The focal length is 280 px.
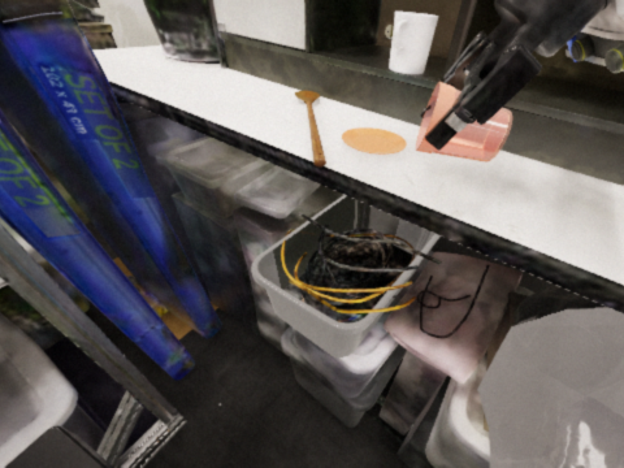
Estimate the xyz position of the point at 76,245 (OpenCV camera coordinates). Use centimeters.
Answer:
(-44.3, 2.1, 61.6)

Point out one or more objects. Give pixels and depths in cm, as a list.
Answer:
- wooden spoon (315, 139): 41.8 cm
- blue carton (13, 186): 51.3 cm
- white mug (406, 39): 44.7 cm

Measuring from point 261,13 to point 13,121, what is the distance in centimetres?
59.2

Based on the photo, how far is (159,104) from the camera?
1.873ft

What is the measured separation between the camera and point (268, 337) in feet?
3.603

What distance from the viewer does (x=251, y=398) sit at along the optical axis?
985 millimetres

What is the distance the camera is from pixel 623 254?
24.8 cm

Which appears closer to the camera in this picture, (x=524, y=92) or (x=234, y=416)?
(x=524, y=92)

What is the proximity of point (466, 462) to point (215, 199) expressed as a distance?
0.798 meters

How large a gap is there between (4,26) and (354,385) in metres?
0.823

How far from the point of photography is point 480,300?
532mm

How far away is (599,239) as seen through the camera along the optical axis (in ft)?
0.869

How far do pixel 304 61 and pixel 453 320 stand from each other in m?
0.615

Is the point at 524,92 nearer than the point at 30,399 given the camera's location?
Yes

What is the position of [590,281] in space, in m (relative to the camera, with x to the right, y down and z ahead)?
(0.266, 0.045, 0.235)

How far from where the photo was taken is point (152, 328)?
2.763ft

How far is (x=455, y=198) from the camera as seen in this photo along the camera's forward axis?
325mm

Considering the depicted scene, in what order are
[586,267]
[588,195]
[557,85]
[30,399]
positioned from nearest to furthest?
[586,267] < [588,195] < [557,85] < [30,399]
